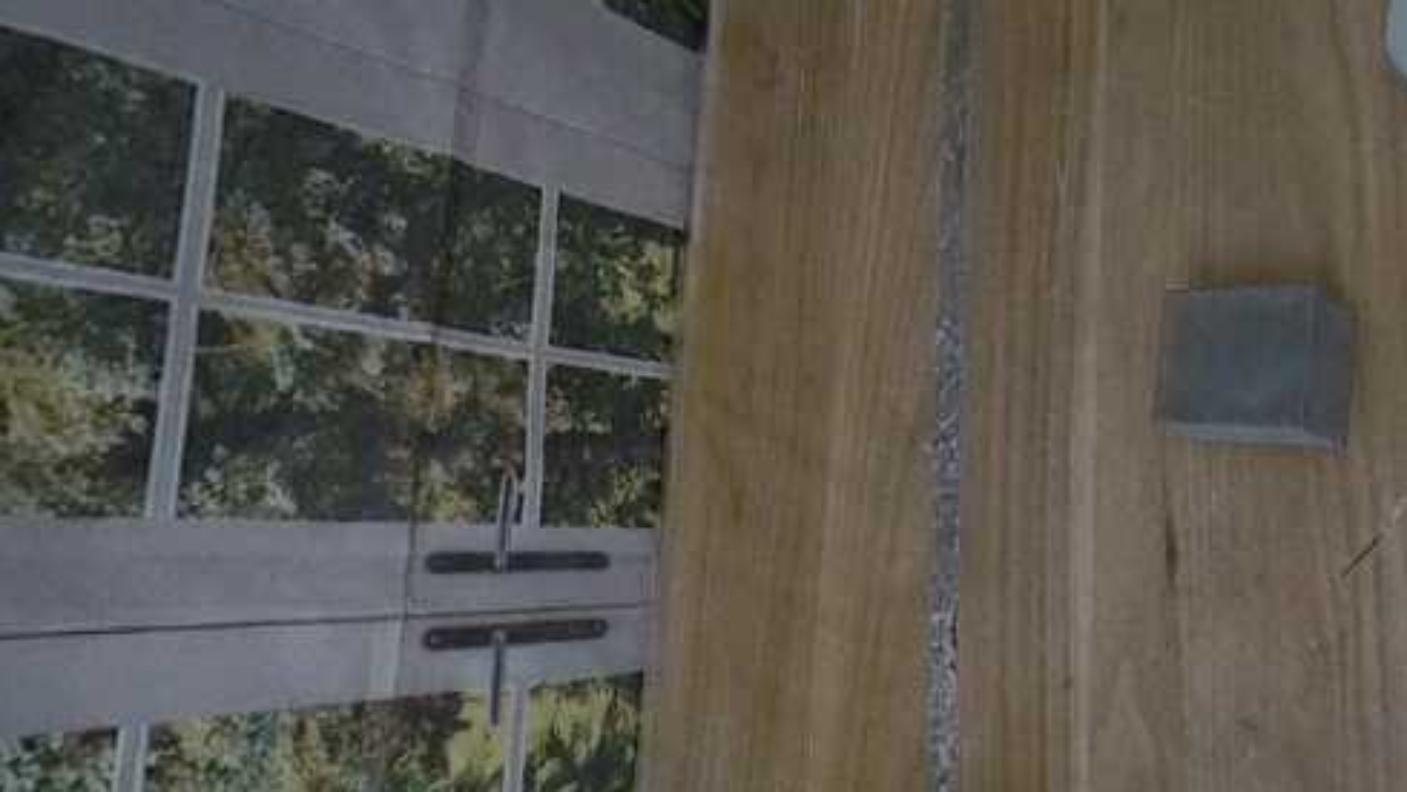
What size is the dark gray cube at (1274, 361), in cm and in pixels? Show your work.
Real span ≈ 7.4 cm
Endpoints: (1157, 355), (1355, 366)
Span in the image = sqrt((1355 - 1157)^2 + (366 - 355)^2) = 198 px
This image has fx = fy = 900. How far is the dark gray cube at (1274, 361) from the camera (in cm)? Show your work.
Depth = focal length * real span / span in the image = 900 * 7.4 / 198 = 33.6 cm
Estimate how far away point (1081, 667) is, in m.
0.414
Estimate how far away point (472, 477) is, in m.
0.574
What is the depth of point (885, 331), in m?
0.532
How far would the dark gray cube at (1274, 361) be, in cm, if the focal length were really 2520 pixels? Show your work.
Depth = focal length * real span / span in the image = 2520 * 7.4 / 198 = 94.2 cm
